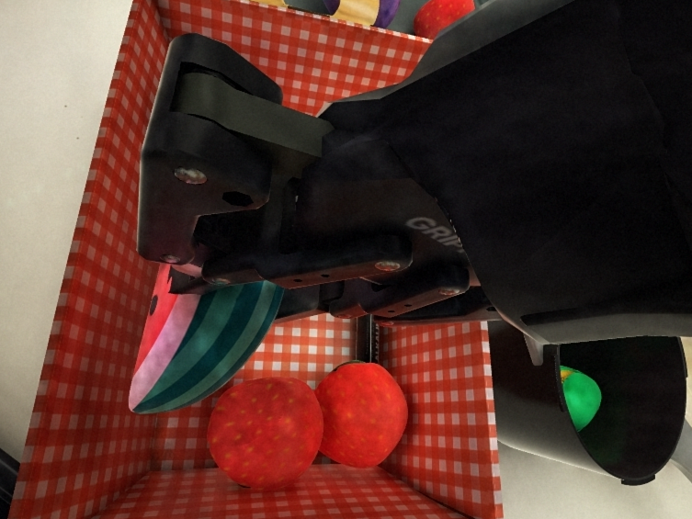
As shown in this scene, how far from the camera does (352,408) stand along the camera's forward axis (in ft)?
0.724

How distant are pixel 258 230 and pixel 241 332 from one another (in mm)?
57

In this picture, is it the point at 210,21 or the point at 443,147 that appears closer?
the point at 443,147

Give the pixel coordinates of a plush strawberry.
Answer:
[274,433]

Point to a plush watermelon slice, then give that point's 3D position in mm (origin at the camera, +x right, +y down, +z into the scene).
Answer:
(188, 370), at (-55, 40, 162)

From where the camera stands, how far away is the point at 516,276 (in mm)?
72

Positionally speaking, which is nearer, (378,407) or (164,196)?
(164,196)

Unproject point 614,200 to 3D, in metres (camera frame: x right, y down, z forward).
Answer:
(0.037, -0.008, 0.058)

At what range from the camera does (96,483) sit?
0.187 metres

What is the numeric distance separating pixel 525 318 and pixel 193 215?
0.069 metres

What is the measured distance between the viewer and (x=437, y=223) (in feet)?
0.322

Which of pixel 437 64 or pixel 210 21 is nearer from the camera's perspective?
pixel 437 64

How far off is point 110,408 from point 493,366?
192mm

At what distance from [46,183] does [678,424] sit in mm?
403

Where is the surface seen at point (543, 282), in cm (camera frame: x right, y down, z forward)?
(3.3, 0.4, 7.1)

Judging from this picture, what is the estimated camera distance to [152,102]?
238 mm

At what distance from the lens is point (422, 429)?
229 millimetres

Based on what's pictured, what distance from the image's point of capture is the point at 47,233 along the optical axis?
0.902 feet

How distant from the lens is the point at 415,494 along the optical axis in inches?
8.57
